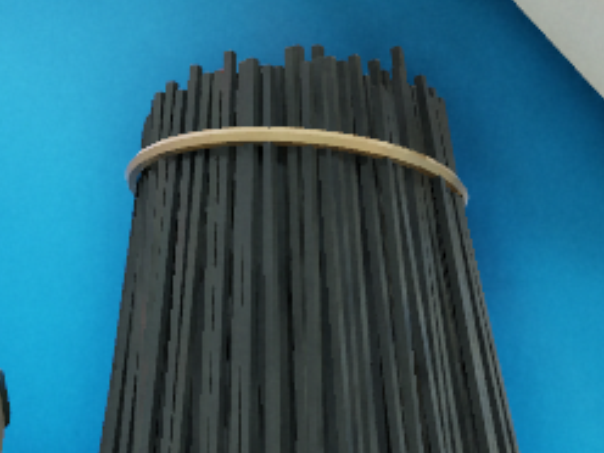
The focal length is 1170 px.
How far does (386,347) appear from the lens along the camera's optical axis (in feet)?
0.421

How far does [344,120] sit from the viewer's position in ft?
0.437

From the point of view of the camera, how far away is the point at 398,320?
0.425 ft

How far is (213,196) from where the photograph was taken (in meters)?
0.133

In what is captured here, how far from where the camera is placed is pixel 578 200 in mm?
160

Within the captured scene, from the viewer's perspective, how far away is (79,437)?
150 millimetres

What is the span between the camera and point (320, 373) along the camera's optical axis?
0.126 metres

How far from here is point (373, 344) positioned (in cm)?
13.0

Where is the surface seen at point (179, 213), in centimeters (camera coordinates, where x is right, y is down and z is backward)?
(-1.4, -0.2, -13.4)

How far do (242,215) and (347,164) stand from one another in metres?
0.013

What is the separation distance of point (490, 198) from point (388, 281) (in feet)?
0.112

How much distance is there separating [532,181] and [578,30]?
2.1 centimetres

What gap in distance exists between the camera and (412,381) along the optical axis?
0.128m

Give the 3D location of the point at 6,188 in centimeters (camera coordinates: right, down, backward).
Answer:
(-4.0, -0.5, -16.0)

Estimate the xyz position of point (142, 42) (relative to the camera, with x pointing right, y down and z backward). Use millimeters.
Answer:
(-23, -26, -166)
